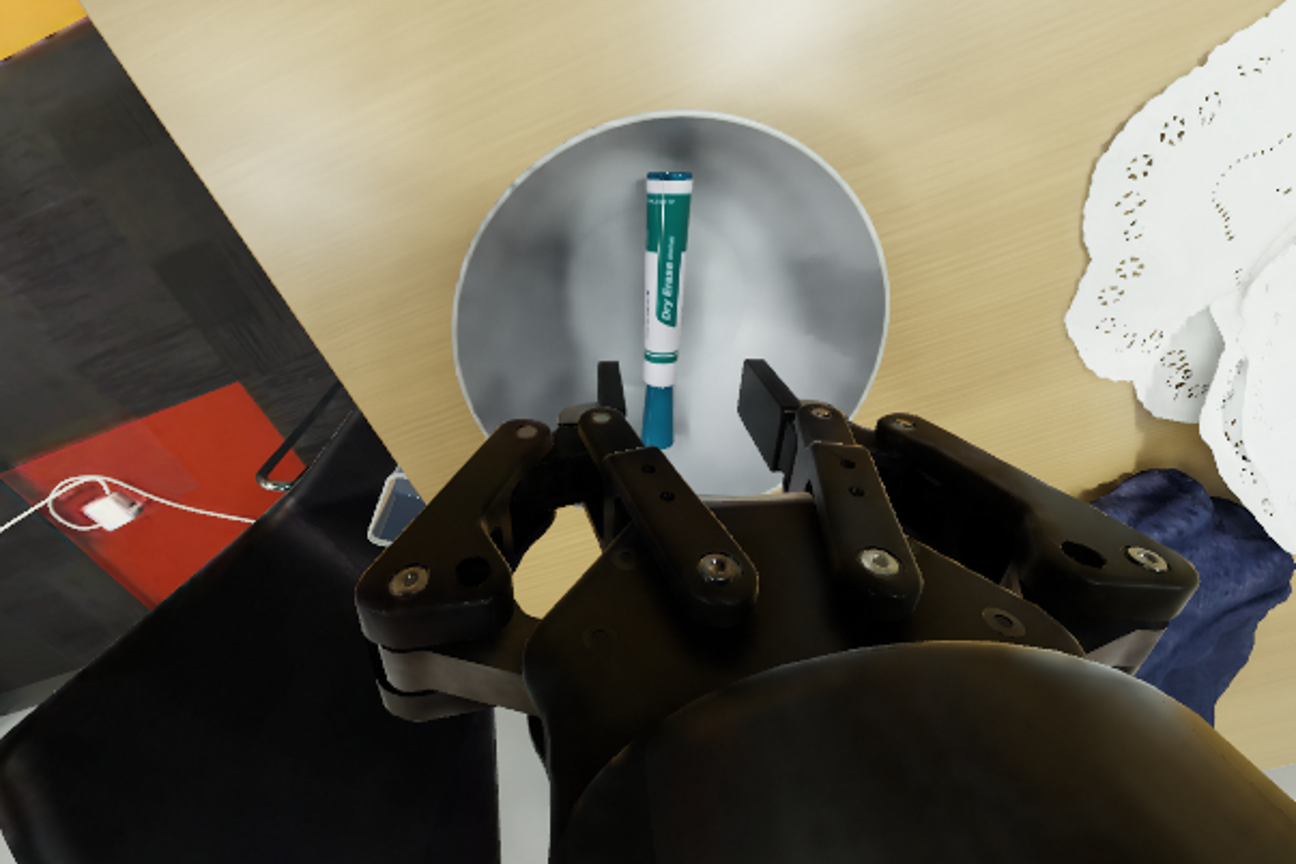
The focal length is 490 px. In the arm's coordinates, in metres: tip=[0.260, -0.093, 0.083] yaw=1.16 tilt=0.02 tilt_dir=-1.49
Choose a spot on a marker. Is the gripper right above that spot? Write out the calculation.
Marker: at (660, 372)
Where the gripper would land: (658, 328)
Gap right in the picture ≈ 0.002 m
Gap up in the picture ≈ -0.022 m
Picture right, in the arm's axes = (cos(yaw), sin(yaw)) = (cos(1.16), sin(1.16)) = (0.399, 0.917)
Picture up, in the arm's axes = (-sin(yaw), cos(yaw)) = (-0.917, 0.399)
Move = gap right × picture right + gap up × picture up = 0.002 × (0.399, 0.917) + (-0.022) × (-0.917, 0.399) = (0.021, -0.007) m
New position = tip + move = (0.260, -0.093) + (0.021, -0.007) = (0.281, -0.100) m
Distance to move = √(0.021² + (-0.007)²) = 0.022 m
Lined up (within 0.02 m)? 0.022 ≥ 0.02, so no
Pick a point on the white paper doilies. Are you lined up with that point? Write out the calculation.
White paper doilies: at (1178, 213)
Where the gripper would land: (658, 328)
Gap right in the picture ≈ 0.256 m
Gap up in the picture ≈ 0.048 m
Picture right, in the arm's axes = (cos(yaw), sin(yaw)) = (cos(1.16), sin(1.16)) = (0.399, 0.917)
Picture up, in the arm's axes = (-sin(yaw), cos(yaw)) = (-0.917, 0.399)
Move = gap right × picture right + gap up × picture up = 0.256 × (0.399, 0.917) + 0.048 × (-0.917, 0.399) = (0.058, 0.254) m
New position = tip + move = (0.260, -0.093) + (0.058, 0.254) = (0.318, 0.161) m
Distance to move = √(0.058² + 0.254²) = 0.261 m
Lined up (within 0.02 m)? 0.261 ≥ 0.02, so no
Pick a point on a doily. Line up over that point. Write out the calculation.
Doily: at (1228, 465)
Where the gripper would land: (658, 328)
Gap right in the picture ≈ 0.318 m
Gap up in the picture ≈ -0.080 m
Picture right, in the arm's axes = (cos(yaw), sin(yaw)) = (cos(1.16), sin(1.16)) = (0.399, 0.917)
Picture up, in the arm's axes = (-sin(yaw), cos(yaw)) = (-0.917, 0.399)
Move = gap right × picture right + gap up × picture up = 0.318 × (0.399, 0.917) + (-0.080) × (-0.917, 0.399) = (0.200, 0.260) m
New position = tip + move = (0.260, -0.093) + (0.200, 0.260) = (0.460, 0.167) m
Distance to move = √(0.200² + 0.260²) = 0.328 m
Already lined up (within 0.02 m)? 0.328 ≥ 0.02, so no
